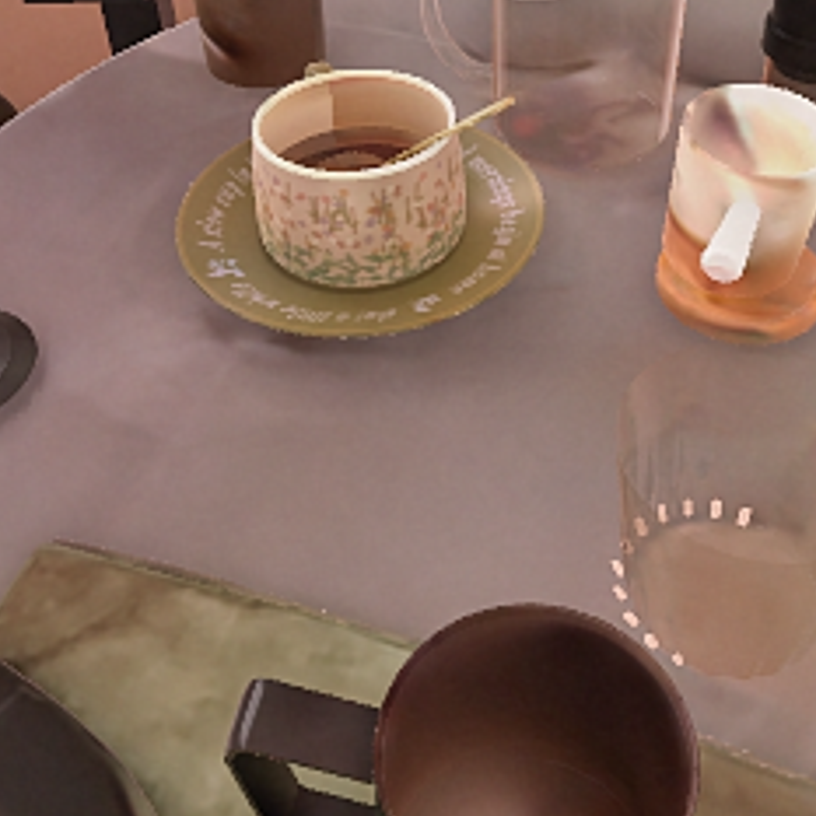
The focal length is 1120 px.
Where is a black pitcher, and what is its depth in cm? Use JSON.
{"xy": [467, 786], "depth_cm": 32.1}
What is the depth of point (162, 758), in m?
0.333
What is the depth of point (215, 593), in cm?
37.7
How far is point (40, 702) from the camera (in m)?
0.323
